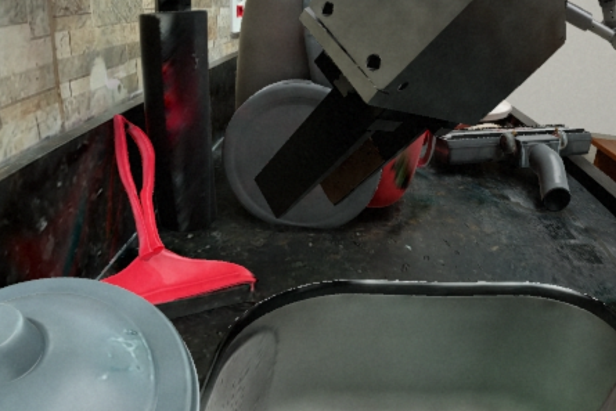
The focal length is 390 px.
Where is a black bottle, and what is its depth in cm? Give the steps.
Position in the image: (182, 205)
Edge pixels: (144, 105), (210, 102)
Size in the image = sqrt((210 - 144)**2 + (105 - 102)**2) = 66 px
Actual size ~ 5.9 cm
Depth = focal length * actual size / size in the image = 390 * 5.9 / 66 = 34.9 cm
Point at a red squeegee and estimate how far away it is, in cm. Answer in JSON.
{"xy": [182, 278], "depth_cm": 27.9}
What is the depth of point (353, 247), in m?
0.35
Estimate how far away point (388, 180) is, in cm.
35.6
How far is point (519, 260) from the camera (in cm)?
31.9
